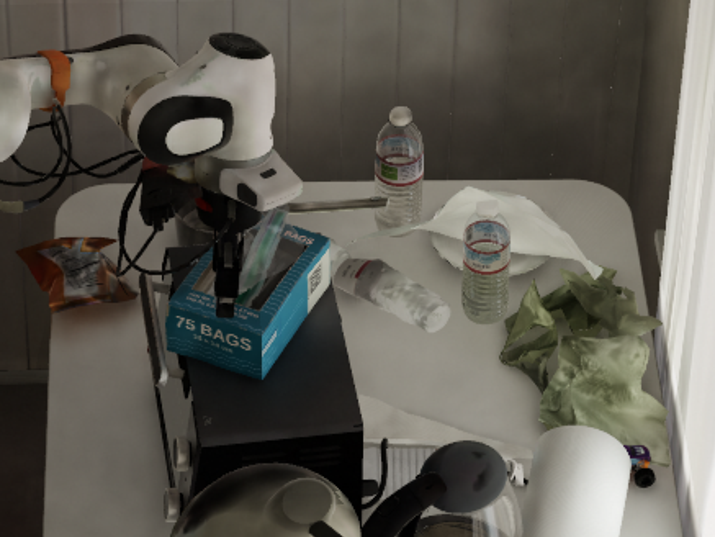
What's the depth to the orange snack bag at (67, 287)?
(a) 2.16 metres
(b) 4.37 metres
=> (b)
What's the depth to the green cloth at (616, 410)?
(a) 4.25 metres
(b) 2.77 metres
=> (a)
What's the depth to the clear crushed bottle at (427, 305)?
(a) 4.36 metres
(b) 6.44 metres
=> (a)
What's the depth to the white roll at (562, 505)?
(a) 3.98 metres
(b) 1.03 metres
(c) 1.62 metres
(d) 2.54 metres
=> (a)
